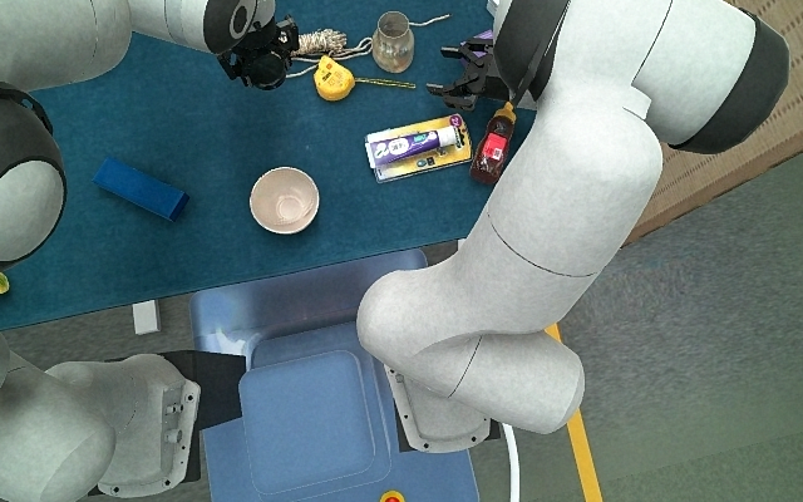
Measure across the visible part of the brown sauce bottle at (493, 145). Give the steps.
Physical span: about 13.0 cm
Opposite edges: (480, 183), (504, 116)
Span in pixels = sqrt((504 - 480)^2 + (183 - 116)^2) = 71 px
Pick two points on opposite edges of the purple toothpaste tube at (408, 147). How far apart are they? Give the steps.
Physical span: about 16.5 cm
Opposite edges: (367, 156), (455, 138)
Span in pixels = sqrt((455 - 367)^2 + (156 - 138)^2) = 90 px
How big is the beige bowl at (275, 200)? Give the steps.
Physical span: about 12.0 cm
Opposite edges: (261, 225), (309, 177)
Span in pixels = sqrt((309 - 261)^2 + (225 - 177)^2) = 68 px
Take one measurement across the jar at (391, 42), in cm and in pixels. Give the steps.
Physical span: about 7.8 cm
Opposite edges: (372, 42), (413, 42)
Span in pixels = 413 - 372 = 41 px
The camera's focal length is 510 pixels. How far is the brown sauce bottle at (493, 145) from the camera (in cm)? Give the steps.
Depth = focal length * physical span / span in pixels = 510 * 13.0 / 71 = 93.4 cm
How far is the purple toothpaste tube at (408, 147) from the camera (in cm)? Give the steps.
Depth = focal length * physical span / span in pixels = 510 * 16.5 / 90 = 93.5 cm
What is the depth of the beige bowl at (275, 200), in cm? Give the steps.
Depth = focal length * physical span / span in pixels = 510 * 12.0 / 68 = 90.0 cm
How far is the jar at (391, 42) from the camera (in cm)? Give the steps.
Depth = focal length * physical span / span in pixels = 510 * 7.8 / 41 = 97.0 cm
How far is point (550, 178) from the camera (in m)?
0.355
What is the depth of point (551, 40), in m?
0.362
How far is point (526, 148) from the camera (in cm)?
37.9
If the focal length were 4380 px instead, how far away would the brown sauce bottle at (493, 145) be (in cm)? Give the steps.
Depth = focal length * physical span / span in pixels = 4380 * 13.0 / 71 = 802.0 cm
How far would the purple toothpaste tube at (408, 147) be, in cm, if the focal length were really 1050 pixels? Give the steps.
Depth = focal length * physical span / span in pixels = 1050 * 16.5 / 90 = 192.5 cm
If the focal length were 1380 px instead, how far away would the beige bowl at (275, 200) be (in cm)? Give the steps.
Depth = focal length * physical span / span in pixels = 1380 * 12.0 / 68 = 243.5 cm
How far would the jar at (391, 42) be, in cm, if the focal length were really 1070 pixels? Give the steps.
Depth = focal length * physical span / span in pixels = 1070 * 7.8 / 41 = 203.6 cm
